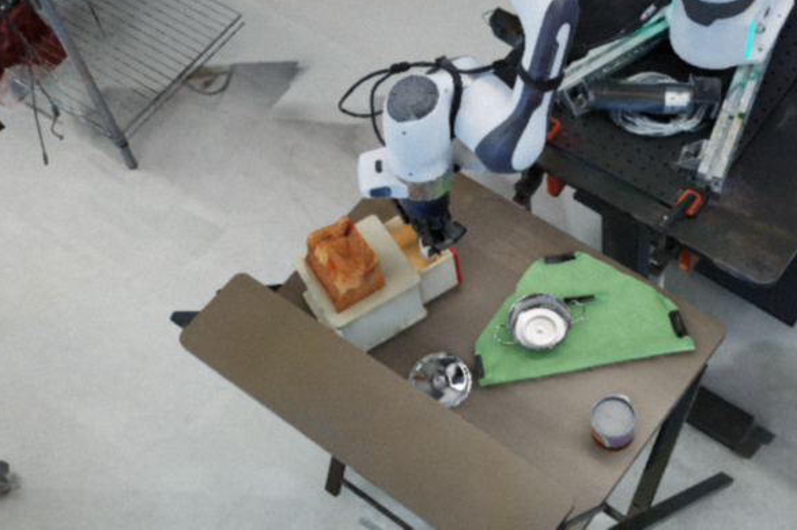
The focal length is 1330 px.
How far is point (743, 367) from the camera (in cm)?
277.2
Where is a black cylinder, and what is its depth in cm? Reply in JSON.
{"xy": [702, 101], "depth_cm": 209.7}
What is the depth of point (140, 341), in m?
2.966
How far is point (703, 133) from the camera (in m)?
2.140
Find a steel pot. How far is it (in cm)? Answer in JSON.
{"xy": [528, 325], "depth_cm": 206.5}
